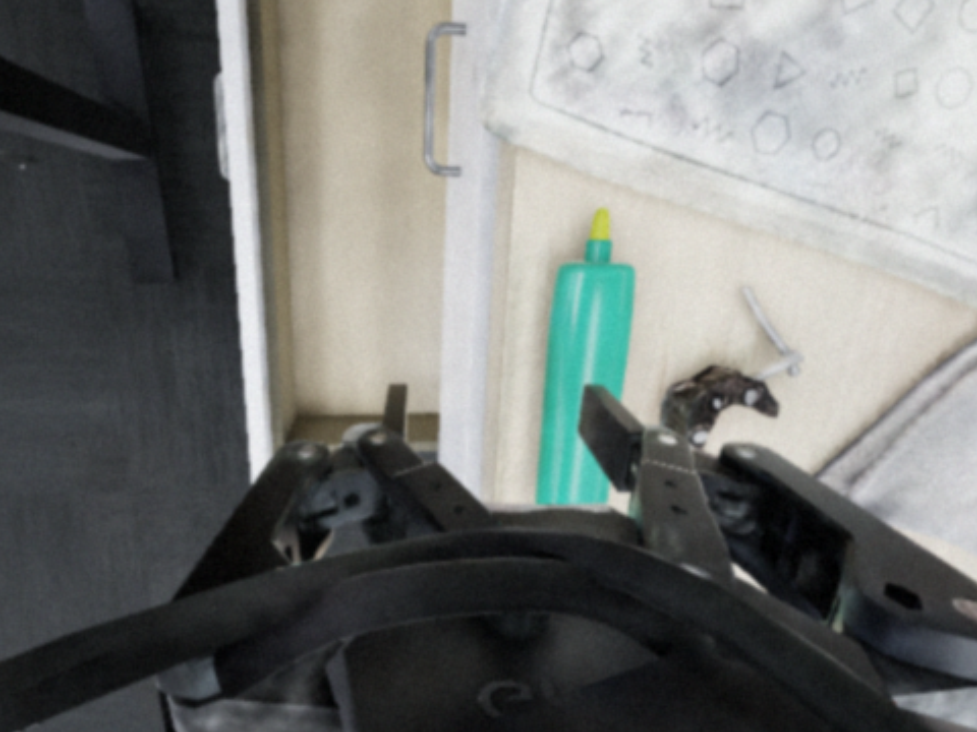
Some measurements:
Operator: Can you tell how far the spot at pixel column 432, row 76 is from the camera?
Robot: 325 millimeters
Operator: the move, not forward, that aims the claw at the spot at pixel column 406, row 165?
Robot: left by 40 millimeters, up by 113 millimeters
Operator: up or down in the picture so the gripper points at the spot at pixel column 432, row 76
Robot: up
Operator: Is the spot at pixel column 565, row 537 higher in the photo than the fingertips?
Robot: no
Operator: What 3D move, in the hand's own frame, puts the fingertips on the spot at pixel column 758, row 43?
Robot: right by 158 millimeters, up by 157 millimeters, forward by 109 millimeters
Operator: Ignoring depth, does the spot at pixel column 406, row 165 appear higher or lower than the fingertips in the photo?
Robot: higher
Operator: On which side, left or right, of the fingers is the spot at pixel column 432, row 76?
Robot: left
